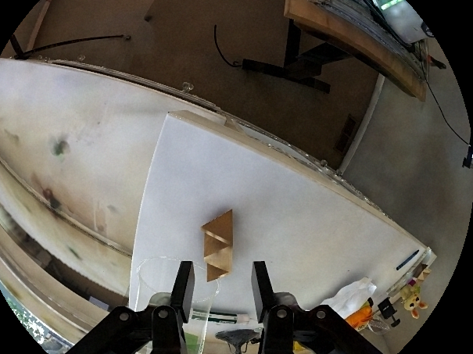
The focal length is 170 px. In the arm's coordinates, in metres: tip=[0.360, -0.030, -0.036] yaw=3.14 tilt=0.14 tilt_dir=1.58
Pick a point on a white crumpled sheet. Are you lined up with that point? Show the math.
White crumpled sheet: at (346, 306)
Where the gripper would land: (222, 258)
Gap right in the image ≈ 0.242 m
Gap up in the image ≈ -0.218 m
Image right, in the arm's axes = (cos(yaw), sin(yaw)) = (cos(3.14), sin(3.14)) = (-1.000, 0.002)
Image up, in the arm's axes = (-sin(yaw), cos(yaw)) = (-0.002, -1.000)
Move = gap right · image right + gap up · image up = 0.242 · (-1.000, 0.002) + (-0.218) · (-0.002, -1.000) = (-0.242, 0.218) m
Goal = tip + move = (0.360, -0.030) + (-0.242, 0.218) = (0.118, 0.188) m
Distance to move = √((-0.242)² + 0.218²) = 0.326 m
Lined up (within 0.02 m)? 0.326 ≥ 0.02, so no
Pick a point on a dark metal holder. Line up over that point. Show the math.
Dark metal holder: at (231, 336)
Where the gripper would land: (222, 258)
Gap right in the image ≈ 0.015 m
Gap up in the image ≈ -0.275 m
Image right, in the arm's axes = (cos(yaw), sin(yaw)) = (cos(3.14), sin(3.14)) = (-1.000, 0.002)
Image up, in the arm's axes = (-sin(yaw), cos(yaw)) = (-0.002, -1.000)
Move = gap right · image right + gap up · image up = 0.015 · (-1.000, 0.002) + (-0.275) · (-0.002, -1.000) = (-0.014, 0.275) m
Goal = tip + move = (0.360, -0.030) + (-0.014, 0.275) = (0.346, 0.245) m
Distance to move = √((-0.014)² + 0.275²) = 0.275 m
Lined up before the move (within 0.02 m)? 0.275 ≥ 0.02, so no
